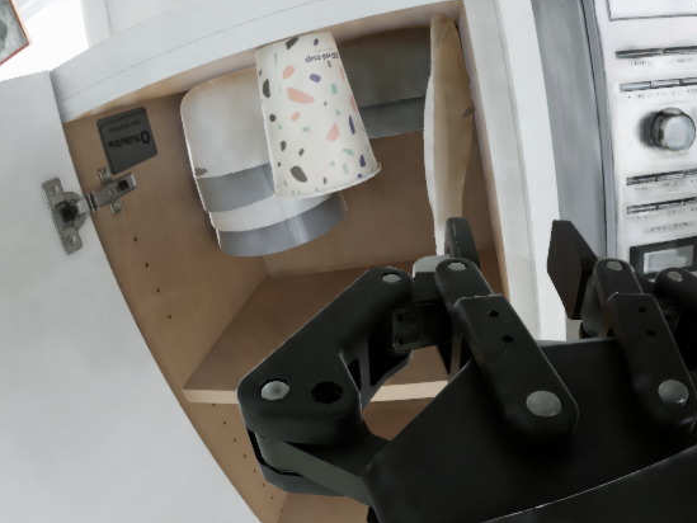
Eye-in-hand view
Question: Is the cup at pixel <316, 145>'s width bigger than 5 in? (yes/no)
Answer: no

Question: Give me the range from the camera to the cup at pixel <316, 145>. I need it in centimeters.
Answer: 30.3 cm

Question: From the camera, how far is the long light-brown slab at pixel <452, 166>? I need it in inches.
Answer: 17.4 in

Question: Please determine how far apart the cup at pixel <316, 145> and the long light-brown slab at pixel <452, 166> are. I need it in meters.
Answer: 0.174 m

